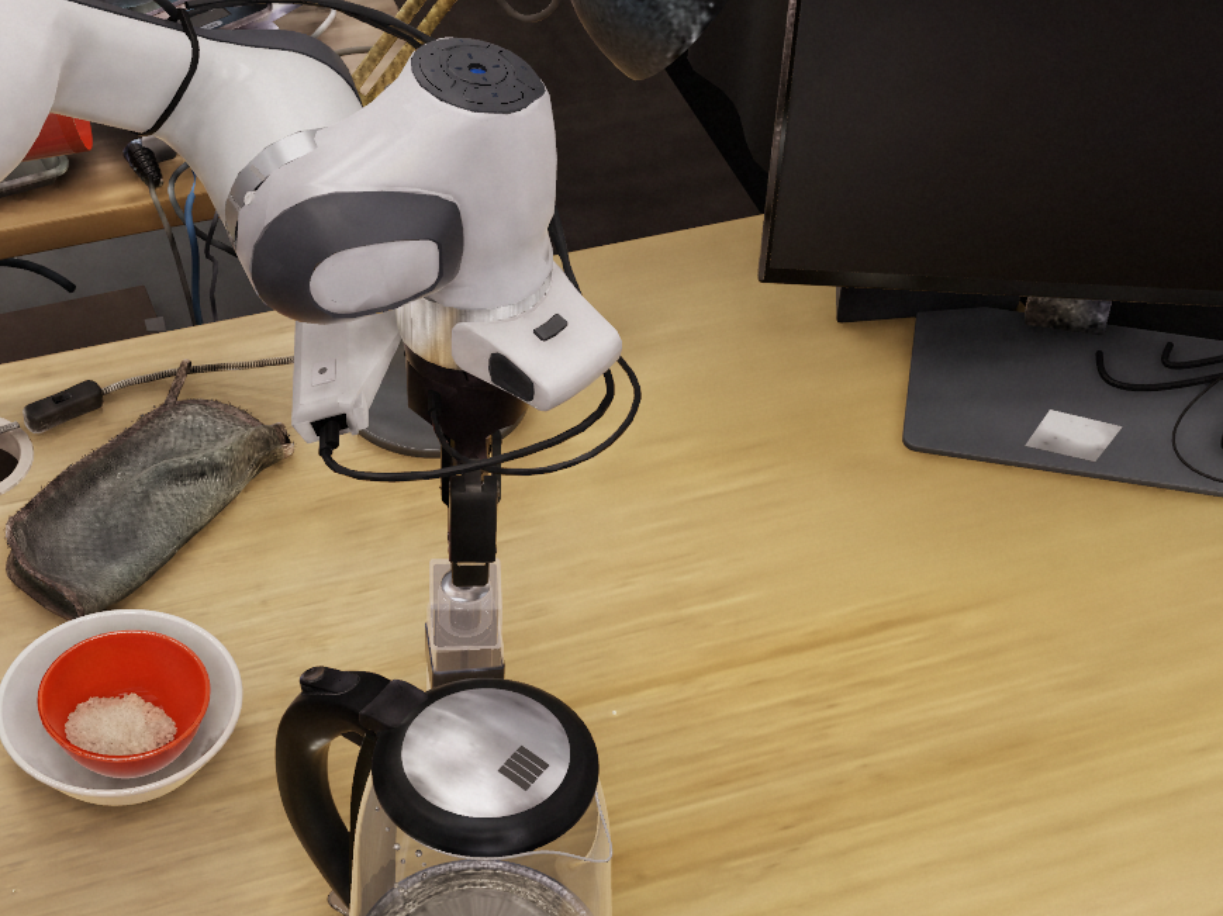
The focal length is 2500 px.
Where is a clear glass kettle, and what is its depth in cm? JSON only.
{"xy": [446, 851], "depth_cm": 132.5}
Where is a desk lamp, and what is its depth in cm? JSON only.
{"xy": [638, 2], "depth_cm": 155.1}
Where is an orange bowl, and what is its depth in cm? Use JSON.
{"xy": [79, 674], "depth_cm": 165.0}
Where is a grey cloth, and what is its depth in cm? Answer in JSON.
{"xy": [124, 498], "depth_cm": 179.0}
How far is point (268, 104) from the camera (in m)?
1.319
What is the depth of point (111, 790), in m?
1.567
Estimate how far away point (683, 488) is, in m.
1.859
